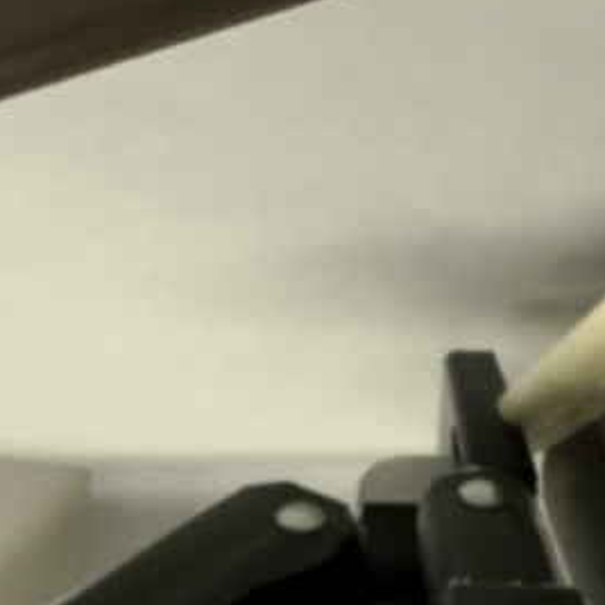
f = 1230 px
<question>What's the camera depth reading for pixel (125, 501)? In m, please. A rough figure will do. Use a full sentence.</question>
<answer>Seen from the camera, pixel (125, 501) lies at a depth of 0.54 m.</answer>
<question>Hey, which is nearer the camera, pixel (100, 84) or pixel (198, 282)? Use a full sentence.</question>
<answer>Between pixel (100, 84) and pixel (198, 282), the lens is nearest to pixel (100, 84).</answer>
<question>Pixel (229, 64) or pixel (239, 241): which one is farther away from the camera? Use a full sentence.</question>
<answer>Of pixel (229, 64) and pixel (239, 241), the one farther from the camera is pixel (239, 241).</answer>
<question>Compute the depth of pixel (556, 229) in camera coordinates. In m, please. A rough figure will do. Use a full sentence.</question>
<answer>Seen from the camera, pixel (556, 229) lies at a depth of 0.13 m.</answer>
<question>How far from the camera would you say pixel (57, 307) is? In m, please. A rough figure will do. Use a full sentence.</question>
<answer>The image puts pixel (57, 307) at a depth of 0.19 m.</answer>
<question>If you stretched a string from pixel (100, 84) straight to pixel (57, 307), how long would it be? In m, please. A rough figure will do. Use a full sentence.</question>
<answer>A straight line from pixel (100, 84) to pixel (57, 307) would be 0.10 m long.</answer>
